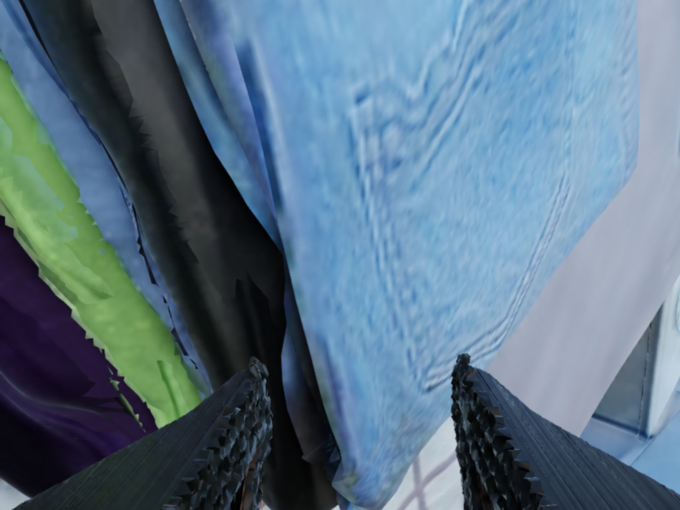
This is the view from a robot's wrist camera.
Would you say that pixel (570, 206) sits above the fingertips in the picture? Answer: yes
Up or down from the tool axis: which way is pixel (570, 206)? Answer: down
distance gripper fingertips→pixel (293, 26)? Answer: 8.1 centimetres
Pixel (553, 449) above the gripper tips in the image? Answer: no
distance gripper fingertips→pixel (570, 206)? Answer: 21.8 centimetres
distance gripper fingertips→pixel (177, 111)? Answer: 8.1 centimetres
